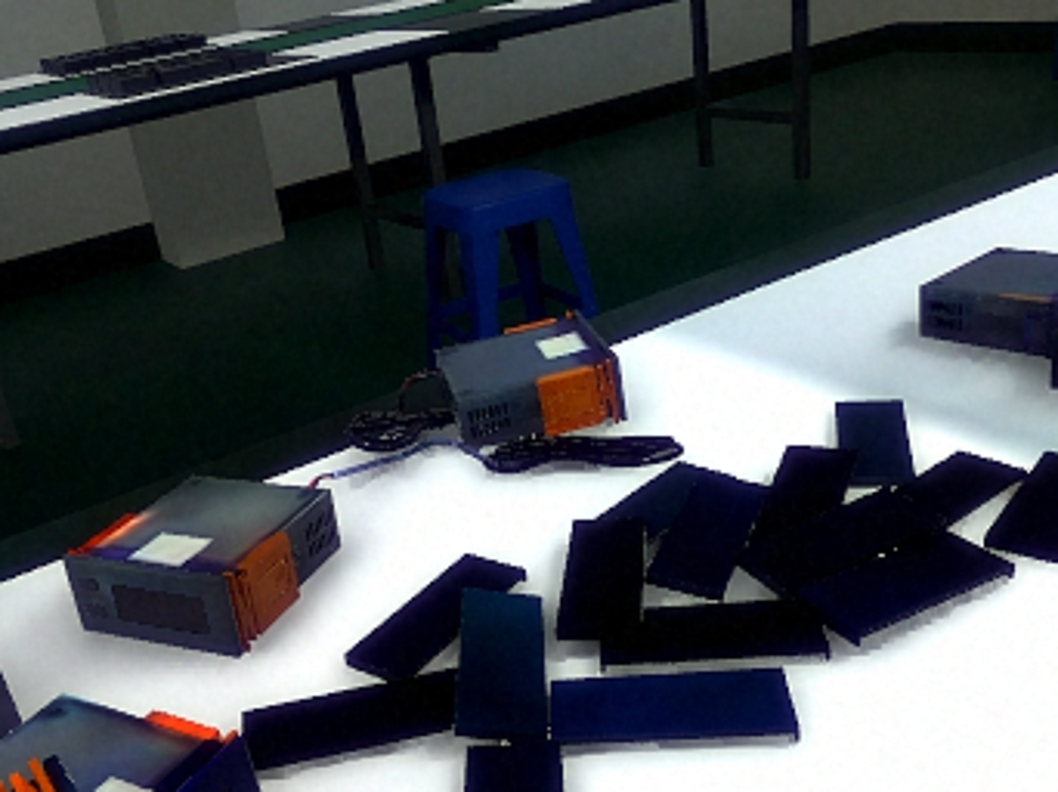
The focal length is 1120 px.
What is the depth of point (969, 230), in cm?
71.9
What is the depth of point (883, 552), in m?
0.391
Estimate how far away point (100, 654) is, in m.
0.424
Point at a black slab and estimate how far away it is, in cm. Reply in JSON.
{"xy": [932, 580], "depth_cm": 37.5}
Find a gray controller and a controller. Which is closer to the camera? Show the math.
Gray controller: at (156, 561), depth ≈ 41.8 cm
Controller: at (580, 372), depth ≈ 52.3 cm
Comparison: 41.8 < 52.3
Answer: gray controller
